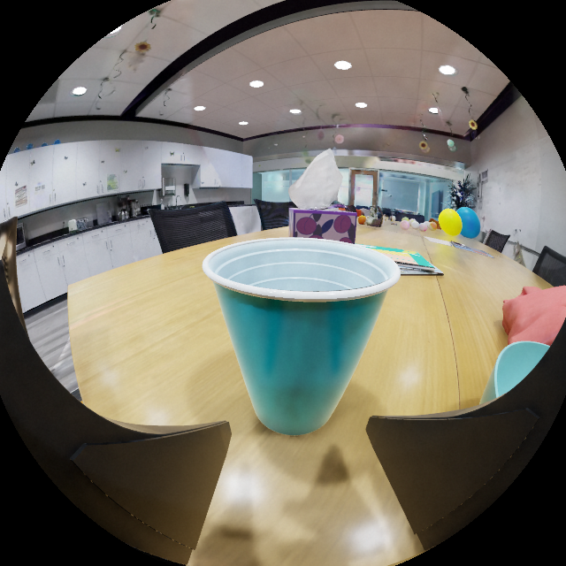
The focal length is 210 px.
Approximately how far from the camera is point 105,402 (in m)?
0.116

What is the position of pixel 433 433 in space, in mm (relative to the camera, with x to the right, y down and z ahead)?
(48, 48, 42)

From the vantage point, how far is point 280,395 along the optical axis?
9.3cm

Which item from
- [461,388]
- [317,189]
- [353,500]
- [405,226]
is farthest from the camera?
[405,226]

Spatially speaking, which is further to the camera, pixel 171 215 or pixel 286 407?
pixel 171 215

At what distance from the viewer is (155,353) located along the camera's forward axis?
0.621 ft

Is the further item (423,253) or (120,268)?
(423,253)

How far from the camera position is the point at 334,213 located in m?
0.337

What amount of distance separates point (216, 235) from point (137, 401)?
3.008 ft

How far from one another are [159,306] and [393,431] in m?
0.326

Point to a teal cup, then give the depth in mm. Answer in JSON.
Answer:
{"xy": [294, 320], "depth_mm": 68}

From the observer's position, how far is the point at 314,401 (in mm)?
95

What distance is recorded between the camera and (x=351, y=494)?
0.073 metres

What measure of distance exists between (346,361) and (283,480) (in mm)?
89

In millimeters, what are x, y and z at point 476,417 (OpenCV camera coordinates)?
(49, 34, 29)

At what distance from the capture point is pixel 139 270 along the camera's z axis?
17.86 inches

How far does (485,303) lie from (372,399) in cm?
37.0

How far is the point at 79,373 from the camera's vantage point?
5.28 inches
